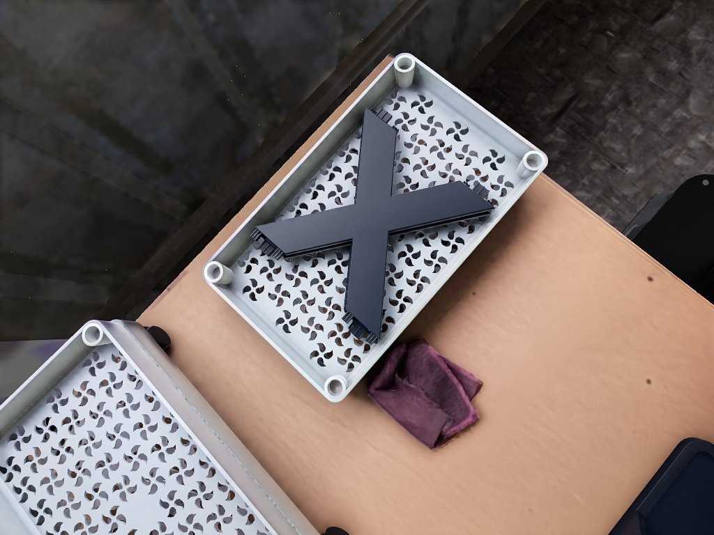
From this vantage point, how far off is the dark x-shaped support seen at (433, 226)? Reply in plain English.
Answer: The camera is 35.9 centimeters from the dark x-shaped support seen at (433, 226).
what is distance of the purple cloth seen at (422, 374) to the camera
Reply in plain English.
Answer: Approximately 36.9 centimeters.
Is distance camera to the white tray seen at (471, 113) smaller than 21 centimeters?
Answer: no
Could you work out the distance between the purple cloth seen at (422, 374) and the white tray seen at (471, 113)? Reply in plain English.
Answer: Looks like 25.0 centimeters.
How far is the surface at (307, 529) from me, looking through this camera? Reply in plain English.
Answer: 33.1 centimeters from the camera.
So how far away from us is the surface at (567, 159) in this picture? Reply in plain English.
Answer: The surface at (567, 159) sits about 125.9 centimeters away.
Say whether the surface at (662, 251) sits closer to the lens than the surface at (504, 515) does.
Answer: no
